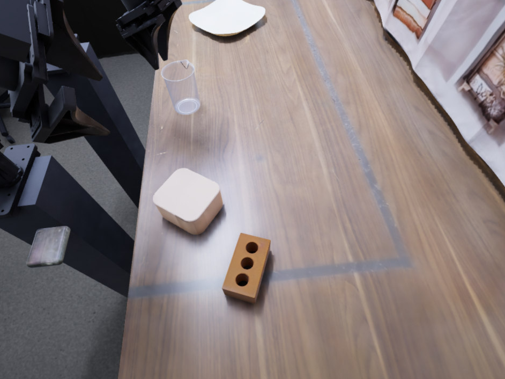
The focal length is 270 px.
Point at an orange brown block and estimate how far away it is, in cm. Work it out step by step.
Pixel: (248, 275)
Opposite edges: (237, 298), (255, 236)
Apparent span = sqrt((255 - 237)^2 + (298 - 236)^2) = 65 px
Real span: about 10.6 cm
Depth = focal length * real span / apparent span = 270 * 10.6 / 65 = 44.0 cm
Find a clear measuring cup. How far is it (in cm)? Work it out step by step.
Pixel: (181, 76)
Opposite edges: (167, 90), (196, 85)
Apparent span = sqrt((196 - 167)^2 + (90 - 85)^2) = 29 px
Real span: about 6.8 cm
Depth = focal length * real span / apparent span = 270 * 6.8 / 29 = 63.3 cm
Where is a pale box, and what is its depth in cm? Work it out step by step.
Pixel: (190, 211)
Opposite edges: (163, 184), (215, 215)
Apparent span = sqrt((215 - 163)^2 + (215 - 184)^2) = 61 px
Real span: about 11.5 cm
Depth = focal length * real span / apparent span = 270 * 11.5 / 61 = 50.9 cm
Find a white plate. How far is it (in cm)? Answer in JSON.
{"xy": [226, 21], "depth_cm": 88.1}
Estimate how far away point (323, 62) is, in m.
0.742
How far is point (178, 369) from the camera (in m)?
0.398
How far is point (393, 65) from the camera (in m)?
0.718
